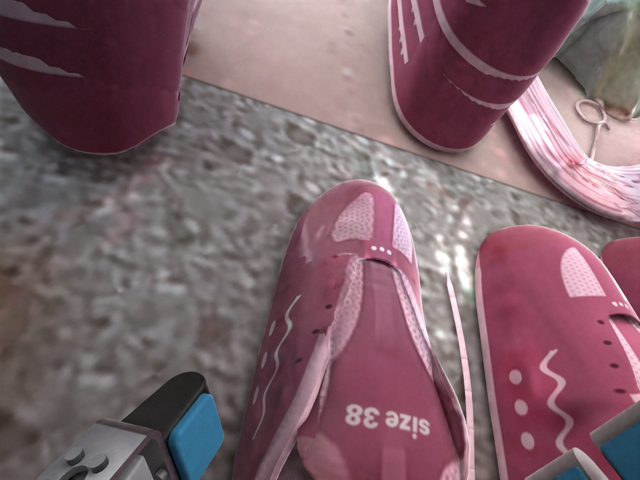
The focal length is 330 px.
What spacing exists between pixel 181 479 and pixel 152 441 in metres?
0.019

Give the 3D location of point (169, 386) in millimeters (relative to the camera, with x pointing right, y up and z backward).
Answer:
(-50, -49, -112)

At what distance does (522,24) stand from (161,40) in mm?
263

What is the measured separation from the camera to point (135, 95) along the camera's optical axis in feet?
0.632

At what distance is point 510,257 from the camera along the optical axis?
28.8 centimetres

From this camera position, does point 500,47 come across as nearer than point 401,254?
No

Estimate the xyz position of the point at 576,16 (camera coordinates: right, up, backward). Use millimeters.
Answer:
(203, 176, -263)

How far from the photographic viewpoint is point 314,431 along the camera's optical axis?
12.9 centimetres

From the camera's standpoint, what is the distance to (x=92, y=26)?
0.152 meters

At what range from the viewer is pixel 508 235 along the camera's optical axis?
309 millimetres

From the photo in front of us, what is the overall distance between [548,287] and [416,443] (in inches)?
7.26

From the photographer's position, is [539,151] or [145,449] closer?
[145,449]

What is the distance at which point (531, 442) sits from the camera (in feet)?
0.721

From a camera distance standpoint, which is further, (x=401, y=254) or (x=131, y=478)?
(x=401, y=254)

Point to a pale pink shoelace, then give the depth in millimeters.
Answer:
(462, 352), 271 millimeters

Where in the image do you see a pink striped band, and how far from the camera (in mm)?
(546, 134), 410 mm

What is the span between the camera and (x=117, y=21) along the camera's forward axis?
6.02 inches

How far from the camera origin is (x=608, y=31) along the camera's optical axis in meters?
0.471

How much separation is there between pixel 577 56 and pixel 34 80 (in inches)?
27.39
